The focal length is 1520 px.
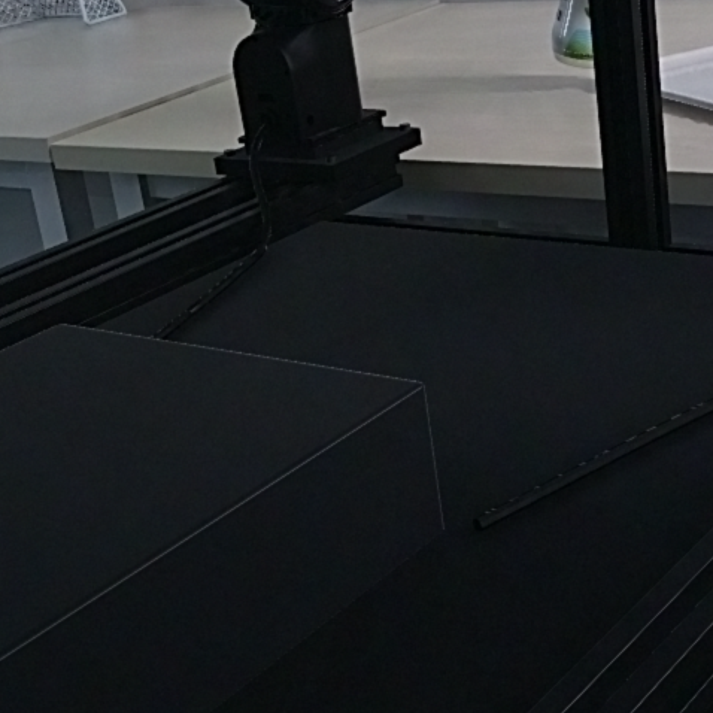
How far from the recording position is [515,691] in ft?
1.74

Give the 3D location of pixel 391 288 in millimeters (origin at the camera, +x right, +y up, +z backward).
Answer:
(22, 43, -962)

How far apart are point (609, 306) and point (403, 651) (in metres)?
0.36

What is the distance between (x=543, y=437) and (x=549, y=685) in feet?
0.68

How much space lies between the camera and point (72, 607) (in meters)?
0.49

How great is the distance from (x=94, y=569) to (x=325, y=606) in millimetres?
111

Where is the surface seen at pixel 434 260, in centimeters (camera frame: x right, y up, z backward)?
(5.2, 6.4, -100.4)

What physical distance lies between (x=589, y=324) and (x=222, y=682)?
1.242 feet

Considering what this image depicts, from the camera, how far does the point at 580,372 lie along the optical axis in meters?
0.79

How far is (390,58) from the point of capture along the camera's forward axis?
65.10 inches

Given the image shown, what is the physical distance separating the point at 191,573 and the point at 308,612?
0.07 meters

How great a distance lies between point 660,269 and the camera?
3.032 ft

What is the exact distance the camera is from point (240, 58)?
115.3 centimetres

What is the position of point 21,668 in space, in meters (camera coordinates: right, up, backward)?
(-0.104, -0.097, -0.476)

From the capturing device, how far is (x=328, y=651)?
0.57m

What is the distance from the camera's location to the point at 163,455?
594 millimetres

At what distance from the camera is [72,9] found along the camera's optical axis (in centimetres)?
238.9
